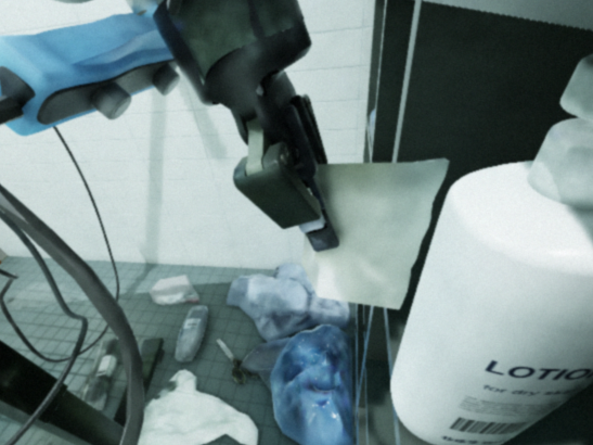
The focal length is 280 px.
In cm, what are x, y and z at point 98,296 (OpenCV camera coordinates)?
(-6.4, 2.4, 8.7)

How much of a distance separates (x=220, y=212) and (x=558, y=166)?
99.9 centimetres

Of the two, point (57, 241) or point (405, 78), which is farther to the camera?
point (405, 78)

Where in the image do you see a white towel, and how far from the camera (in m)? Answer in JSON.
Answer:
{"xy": [172, 430], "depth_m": 0.728}

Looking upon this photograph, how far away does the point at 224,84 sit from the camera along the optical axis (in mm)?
142

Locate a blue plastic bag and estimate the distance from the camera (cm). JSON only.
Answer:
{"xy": [299, 385], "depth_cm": 70.7}

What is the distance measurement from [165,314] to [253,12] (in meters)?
1.12

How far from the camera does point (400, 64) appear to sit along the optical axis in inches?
16.99

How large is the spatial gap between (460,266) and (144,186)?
1.09 metres

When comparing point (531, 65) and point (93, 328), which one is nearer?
point (531, 65)

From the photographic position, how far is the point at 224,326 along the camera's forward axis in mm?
978

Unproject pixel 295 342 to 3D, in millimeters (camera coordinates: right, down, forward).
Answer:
(-6, 359, 815)

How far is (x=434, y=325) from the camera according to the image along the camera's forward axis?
0.13 metres

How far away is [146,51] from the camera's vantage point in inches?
7.04

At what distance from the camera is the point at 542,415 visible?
0.469 feet

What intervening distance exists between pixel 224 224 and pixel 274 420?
25.80 inches

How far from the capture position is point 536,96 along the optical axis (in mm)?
212

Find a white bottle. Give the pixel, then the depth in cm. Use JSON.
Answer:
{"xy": [468, 370], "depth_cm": 12.4}

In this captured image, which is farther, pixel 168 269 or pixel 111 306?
pixel 168 269

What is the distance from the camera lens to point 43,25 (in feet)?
2.35
